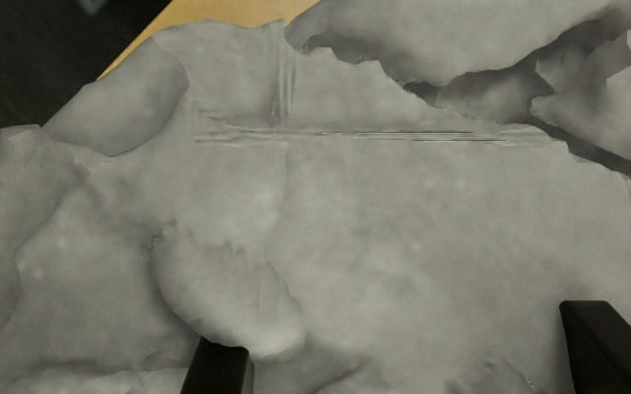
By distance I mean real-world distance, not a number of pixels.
Q1. Measure the straight-line distance from the spot at pixel x=314, y=221 to the spot at pixel x=339, y=90.
A1. 0.022 m.

Q2. i need the depth for the spot at pixel x=314, y=221
(A) 0.096 m
(B) 0.374 m
(C) 0.190 m
A2. (A) 0.096 m

Q3. From the camera's point of view, is the spot at pixel x=346, y=32 more than 0.2 m away?
(A) No
(B) Yes
A3. (A) No

Q4. Distance from camera to the spot at pixel x=456, y=11: does it exceed 0.05 m?
(A) No
(B) Yes
A4. (B) Yes

Q5. Camera distance of the spot at pixel x=546, y=229?
(A) 0.100 m
(B) 0.159 m
A5. (A) 0.100 m

Q6. Estimate depth: the spot at pixel x=570, y=104.
(A) 0.110 m
(B) 0.416 m
(C) 0.214 m
A6. (A) 0.110 m

